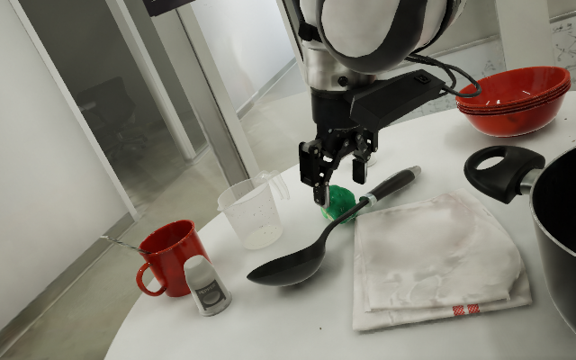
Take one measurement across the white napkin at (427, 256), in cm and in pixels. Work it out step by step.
Actual size ~ 17.5 cm
Opposite edges: (353, 268), (514, 243)
Apparent size = sqrt((514 - 353)**2 + (268 - 243)**2) = 163 px
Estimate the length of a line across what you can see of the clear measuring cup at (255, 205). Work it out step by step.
Actual size ~ 11.1 cm
Opposite edges: (243, 180), (273, 241)
Apparent size = sqrt((273 - 243)**2 + (241 - 180)**2) = 68 px
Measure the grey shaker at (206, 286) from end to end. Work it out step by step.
Actual size ~ 7.8 cm
Opposite edges: (192, 257), (220, 313)
Apparent size = sqrt((220 - 192)**2 + (313 - 257)**2) = 63 px
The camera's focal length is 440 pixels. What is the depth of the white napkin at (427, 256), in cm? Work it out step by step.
Depth = focal length * actual size / apparent size = 440 * 17.5 / 163 = 47.2 cm
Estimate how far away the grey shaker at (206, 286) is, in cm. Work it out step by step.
Depth = focal length * actual size / apparent size = 440 * 7.8 / 63 = 54.5 cm
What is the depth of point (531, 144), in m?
0.648
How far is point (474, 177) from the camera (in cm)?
40.6
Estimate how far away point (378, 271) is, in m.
0.493
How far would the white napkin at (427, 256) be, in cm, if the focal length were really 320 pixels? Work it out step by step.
Depth = focal length * actual size / apparent size = 320 * 17.5 / 163 = 34.4 cm
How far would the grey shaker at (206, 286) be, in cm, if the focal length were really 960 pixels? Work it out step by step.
Depth = focal length * actual size / apparent size = 960 * 7.8 / 63 = 118.9 cm
